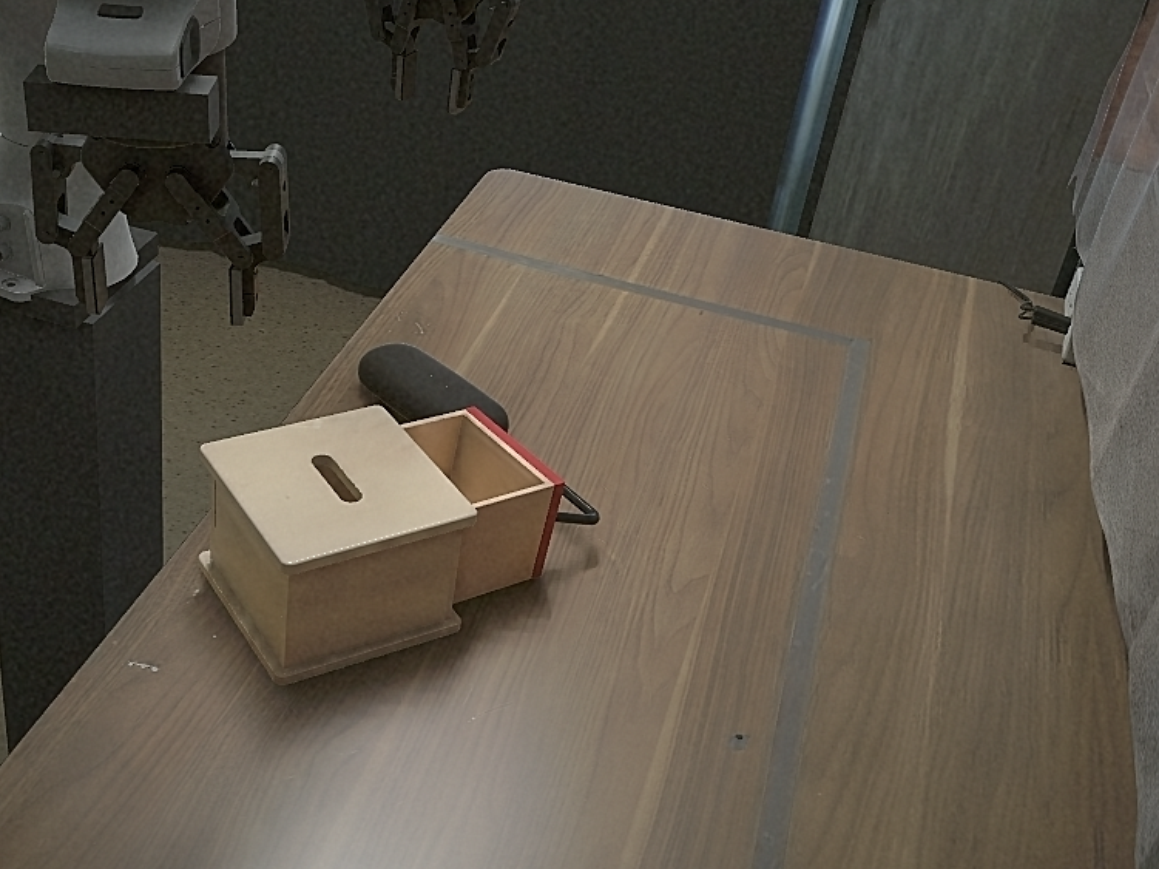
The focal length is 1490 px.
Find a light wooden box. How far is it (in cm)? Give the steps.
Pixel: (391, 573)
Opposite edges: (310, 419), (366, 660)
Span in pixels = sqrt((366 - 310)^2 + (660 - 419)^2) = 247 px
Real span: about 18.3 cm
Depth = focal length * real span / span in pixels = 1490 * 18.3 / 247 = 110.4 cm
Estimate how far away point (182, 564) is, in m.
1.135
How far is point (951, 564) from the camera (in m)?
1.220
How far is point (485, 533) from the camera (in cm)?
108.5
